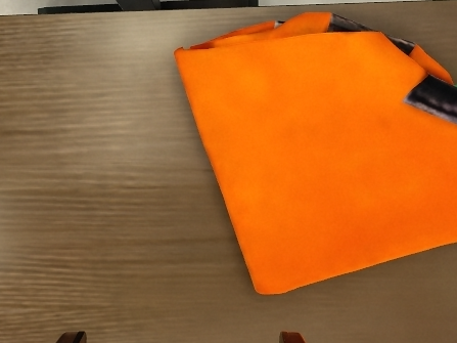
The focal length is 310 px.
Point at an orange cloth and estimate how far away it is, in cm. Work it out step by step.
Position in the image: (339, 157)
Edges: (317, 12), (389, 259)
Span in pixels = sqrt((389 - 317)**2 + (259 - 12)**2) = 257 px
Actual span ~ 14.4 cm
Depth = focal length * actual span / span in pixels = 310 * 14.4 / 257 = 17.4 cm
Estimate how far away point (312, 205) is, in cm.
17.6
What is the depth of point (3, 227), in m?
0.195
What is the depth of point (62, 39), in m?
0.189
